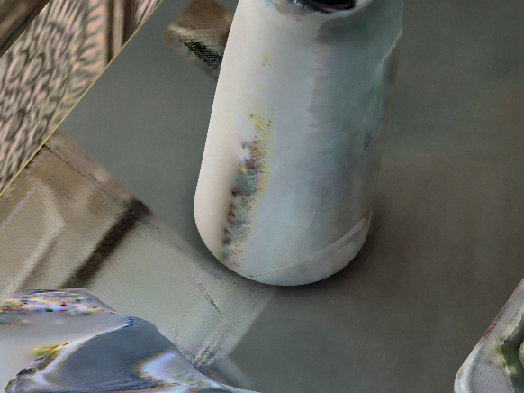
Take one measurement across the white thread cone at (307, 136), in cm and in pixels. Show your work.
Real span ≈ 7.0 cm
Edges: (210, 119), (382, 150)
Span in the image = sqrt((382 - 210)^2 + (150 - 119)^2) = 175 px
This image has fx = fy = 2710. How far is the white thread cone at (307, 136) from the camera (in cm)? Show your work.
Depth = focal length * real span / span in the image = 2710 * 7.0 / 175 = 108.4 cm
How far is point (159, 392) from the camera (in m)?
0.957
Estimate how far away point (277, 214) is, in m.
1.095
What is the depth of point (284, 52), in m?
1.013
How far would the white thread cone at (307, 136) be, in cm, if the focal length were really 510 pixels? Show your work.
Depth = focal length * real span / span in the image = 510 * 7.0 / 175 = 20.4 cm
